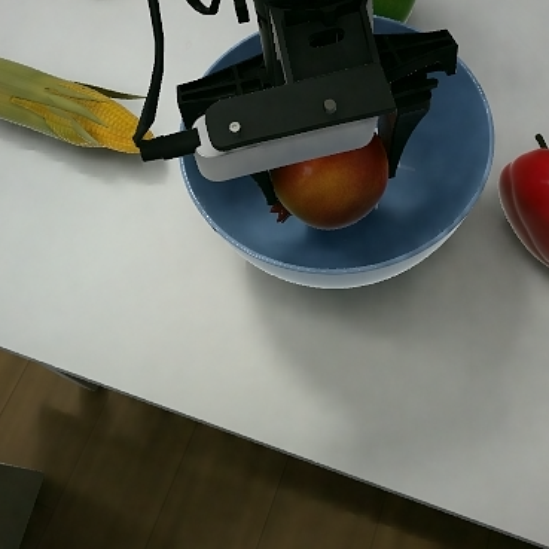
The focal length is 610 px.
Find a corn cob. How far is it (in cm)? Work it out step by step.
Pixel: (60, 106)
Opposite edges: (36, 130), (51, 74)
Size in pixels = sqrt((51 - 36)**2 + (130 - 74)**2) = 58 px
Real size ~ 4.8 cm
Depth = focal length * real size / size in pixels = 610 * 4.8 / 58 = 50.5 cm
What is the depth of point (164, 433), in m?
1.153
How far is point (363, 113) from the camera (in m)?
0.273
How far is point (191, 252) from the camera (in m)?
0.466
